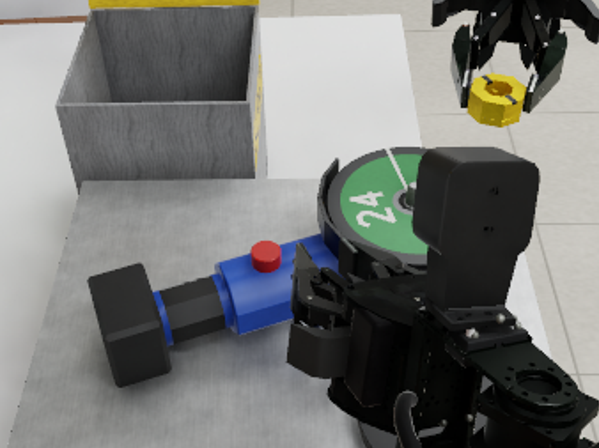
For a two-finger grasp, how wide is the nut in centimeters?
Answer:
4.2 centimetres
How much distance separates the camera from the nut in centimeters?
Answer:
70.2 centimetres
